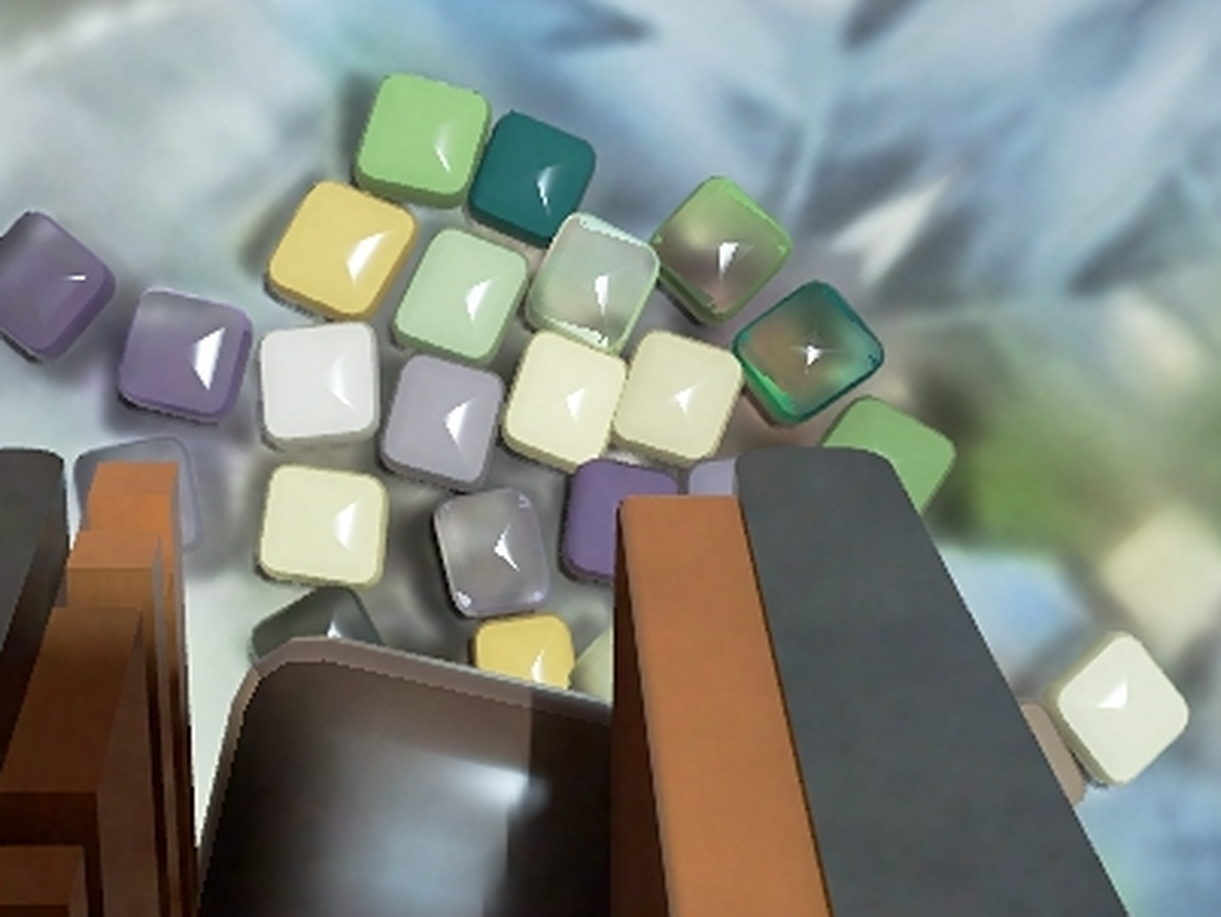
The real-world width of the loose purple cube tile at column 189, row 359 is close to 1.2 centimeters.
